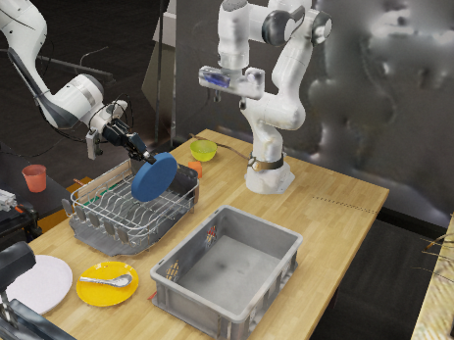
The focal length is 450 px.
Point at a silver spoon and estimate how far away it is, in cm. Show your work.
Location: (128, 278)
Edges: (79, 280), (131, 280)
Span in the image = 131 - 79 = 52 px
True span ≈ 14.7 cm
Depth = focal length · true span / span in the image = 450 · 14.7 / 52 = 127.2 cm
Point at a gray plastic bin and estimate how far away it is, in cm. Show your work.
Location: (244, 287)
Edges: (186, 323), (259, 217)
Span in the image = √((259 - 186)² + (323 - 217)²) = 129 px
True span ≈ 40.2 cm
Depth = focal length · true span / span in the image = 450 · 40.2 / 129 = 140.2 cm
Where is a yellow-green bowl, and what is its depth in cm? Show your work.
Location: (207, 150)
Edges: (191, 150), (216, 150)
Span in the image = 216 - 191 = 25 px
True span ≈ 11.2 cm
Depth = focal length · true span / span in the image = 450 · 11.2 / 25 = 201.6 cm
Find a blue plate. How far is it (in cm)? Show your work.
Location: (149, 183)
Edges: (133, 197), (173, 157)
Span in the image = √((173 - 133)² + (197 - 157)²) = 57 px
True span ≈ 17.7 cm
Depth = focal length · true span / span in the image = 450 · 17.7 / 57 = 139.7 cm
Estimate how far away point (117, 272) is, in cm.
136.7
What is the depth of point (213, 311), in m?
1.125
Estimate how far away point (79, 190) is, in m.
1.540
